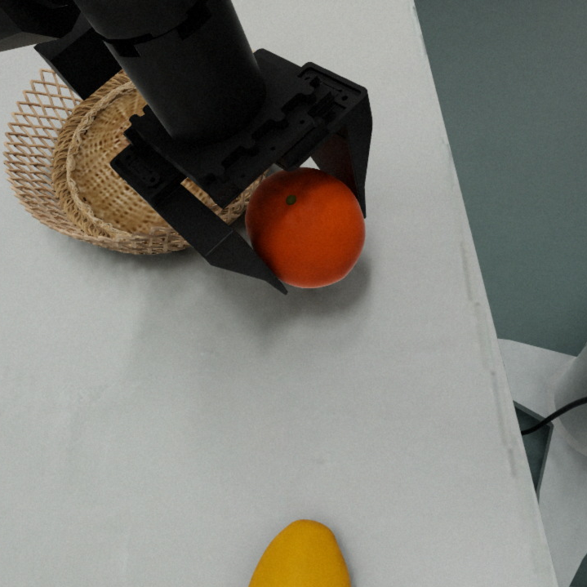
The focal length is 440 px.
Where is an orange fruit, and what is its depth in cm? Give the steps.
Location: (300, 252)
Opposite edges: (262, 182), (350, 270)
Size in pixels = √((350 - 262)² + (270 - 182)²) = 124 px
Physical size ≈ 7.6 cm
Depth = focal length · physical size / size in pixels = 440 · 7.6 / 124 = 27.0 cm
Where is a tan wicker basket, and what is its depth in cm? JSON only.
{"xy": [94, 144], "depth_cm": 47.1}
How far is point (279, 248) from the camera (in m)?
0.253
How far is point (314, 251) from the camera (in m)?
0.250
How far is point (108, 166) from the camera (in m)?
0.448
